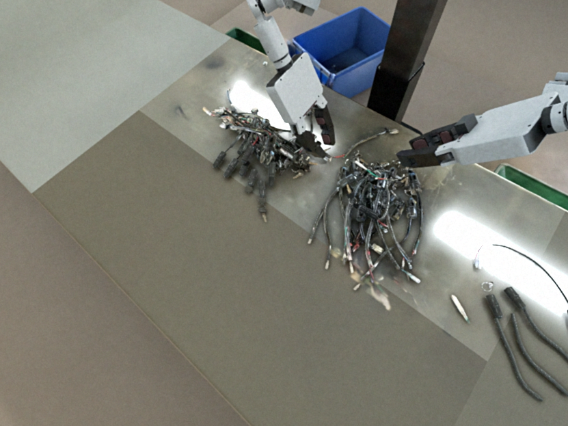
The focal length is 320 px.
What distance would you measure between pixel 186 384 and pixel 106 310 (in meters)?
0.587

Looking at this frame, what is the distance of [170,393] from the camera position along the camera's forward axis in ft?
4.817

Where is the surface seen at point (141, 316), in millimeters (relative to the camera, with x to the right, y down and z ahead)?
(-744, 540, 1628)

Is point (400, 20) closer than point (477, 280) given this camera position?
No

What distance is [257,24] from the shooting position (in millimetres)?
768

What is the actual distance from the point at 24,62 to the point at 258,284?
145.6 centimetres

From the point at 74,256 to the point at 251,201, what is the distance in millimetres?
1389

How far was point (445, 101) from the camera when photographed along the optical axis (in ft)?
7.183

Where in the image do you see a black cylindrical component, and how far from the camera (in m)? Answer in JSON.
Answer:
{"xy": [368, 213], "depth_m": 0.904}

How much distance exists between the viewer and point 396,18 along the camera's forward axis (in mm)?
1058

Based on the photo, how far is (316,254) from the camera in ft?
3.005

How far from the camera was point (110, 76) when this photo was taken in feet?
4.239

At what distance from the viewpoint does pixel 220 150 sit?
109.8cm

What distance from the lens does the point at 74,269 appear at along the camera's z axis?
1758mm

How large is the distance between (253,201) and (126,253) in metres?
0.414

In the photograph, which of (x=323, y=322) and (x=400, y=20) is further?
(x=400, y=20)

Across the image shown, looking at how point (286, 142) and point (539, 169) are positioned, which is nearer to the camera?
point (286, 142)

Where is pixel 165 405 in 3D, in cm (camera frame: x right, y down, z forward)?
(-54.5, 88.8, 144.7)
